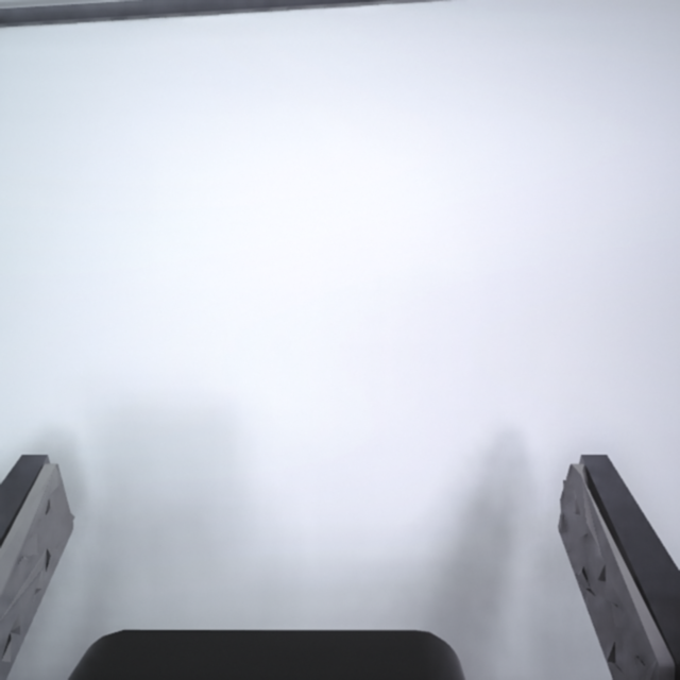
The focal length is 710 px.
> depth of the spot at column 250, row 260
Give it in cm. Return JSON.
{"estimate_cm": 15.7}
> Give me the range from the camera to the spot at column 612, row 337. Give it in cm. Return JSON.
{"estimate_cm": 15.4}
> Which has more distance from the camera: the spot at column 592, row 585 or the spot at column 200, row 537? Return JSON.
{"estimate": "spot at column 200, row 537"}
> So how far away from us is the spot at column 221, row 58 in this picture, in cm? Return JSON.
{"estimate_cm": 16.6}
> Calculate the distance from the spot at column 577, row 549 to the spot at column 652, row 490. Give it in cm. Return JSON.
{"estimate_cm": 4.3}
